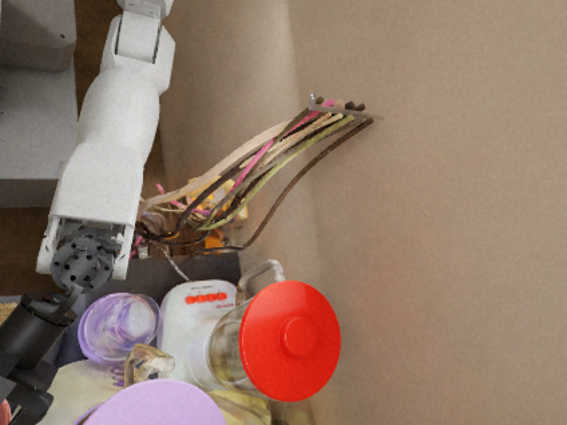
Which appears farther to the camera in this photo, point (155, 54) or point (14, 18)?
point (14, 18)

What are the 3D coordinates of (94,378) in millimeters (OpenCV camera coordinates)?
(-272, 241, 699)

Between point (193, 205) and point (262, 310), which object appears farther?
point (193, 205)

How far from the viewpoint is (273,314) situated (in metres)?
0.56

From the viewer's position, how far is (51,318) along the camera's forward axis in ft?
1.70

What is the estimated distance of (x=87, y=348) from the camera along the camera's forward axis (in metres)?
0.71

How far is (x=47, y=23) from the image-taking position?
1.01 metres

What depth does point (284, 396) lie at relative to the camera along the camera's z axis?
538 mm

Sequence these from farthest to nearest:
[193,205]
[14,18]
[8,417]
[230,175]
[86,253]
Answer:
[14,18]
[193,205]
[230,175]
[8,417]
[86,253]

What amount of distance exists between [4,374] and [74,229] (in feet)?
0.67

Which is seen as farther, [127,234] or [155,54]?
[155,54]

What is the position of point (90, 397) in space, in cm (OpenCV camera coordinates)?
(-25.7, 24.8, 65.0)

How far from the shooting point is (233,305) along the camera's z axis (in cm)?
83.3

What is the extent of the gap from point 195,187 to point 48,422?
0.37 metres

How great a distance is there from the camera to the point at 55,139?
3.555ft

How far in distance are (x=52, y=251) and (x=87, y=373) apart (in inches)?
10.04

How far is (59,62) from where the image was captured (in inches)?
43.20

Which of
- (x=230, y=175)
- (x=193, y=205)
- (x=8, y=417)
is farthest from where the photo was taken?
(x=193, y=205)

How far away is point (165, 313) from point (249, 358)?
30.4 centimetres

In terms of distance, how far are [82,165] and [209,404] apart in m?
0.33

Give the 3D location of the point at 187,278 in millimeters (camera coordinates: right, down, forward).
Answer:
(-179, 125, 885)

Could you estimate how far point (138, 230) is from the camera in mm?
924

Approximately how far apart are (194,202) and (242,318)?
0.887 feet
